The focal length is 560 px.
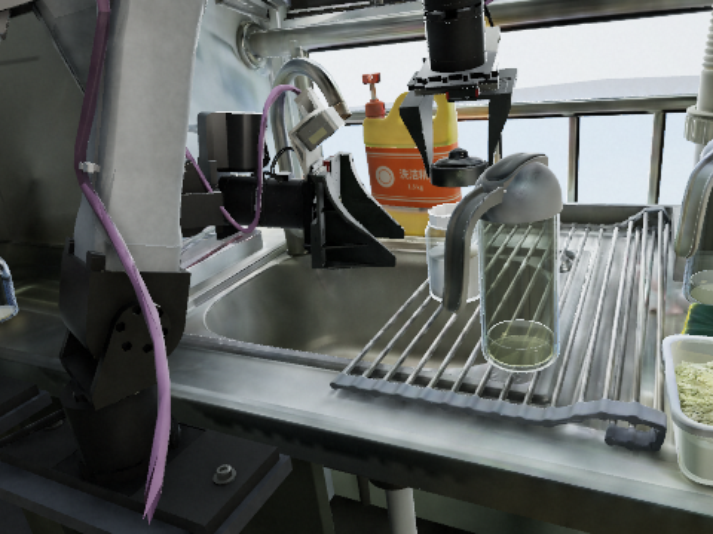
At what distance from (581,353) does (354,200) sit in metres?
0.310

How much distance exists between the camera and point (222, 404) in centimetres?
50.6

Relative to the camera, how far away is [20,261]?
3.271 ft

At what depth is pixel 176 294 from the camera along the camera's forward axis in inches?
14.73

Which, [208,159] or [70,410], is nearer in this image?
[70,410]

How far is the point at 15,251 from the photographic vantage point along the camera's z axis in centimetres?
99.1

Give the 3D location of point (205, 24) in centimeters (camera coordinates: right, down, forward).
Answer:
(-25.3, -40.9, 95.0)

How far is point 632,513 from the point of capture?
1.146ft

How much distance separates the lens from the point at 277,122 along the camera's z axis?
2.651ft

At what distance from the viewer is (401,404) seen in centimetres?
47.4

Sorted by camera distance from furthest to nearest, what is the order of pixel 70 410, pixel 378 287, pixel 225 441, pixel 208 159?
pixel 378 287 > pixel 208 159 > pixel 225 441 > pixel 70 410

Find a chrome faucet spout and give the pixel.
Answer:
(334, 98)

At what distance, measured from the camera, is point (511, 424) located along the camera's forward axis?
430mm

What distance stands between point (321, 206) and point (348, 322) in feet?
1.261

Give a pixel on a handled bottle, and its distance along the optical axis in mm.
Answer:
(522, 254), 426 mm

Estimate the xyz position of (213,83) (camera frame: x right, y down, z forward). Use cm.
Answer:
(-24.7, -31.7, 97.5)

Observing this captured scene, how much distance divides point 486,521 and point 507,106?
1061 millimetres

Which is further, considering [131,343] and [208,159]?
[208,159]

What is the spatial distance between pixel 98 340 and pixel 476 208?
0.869ft
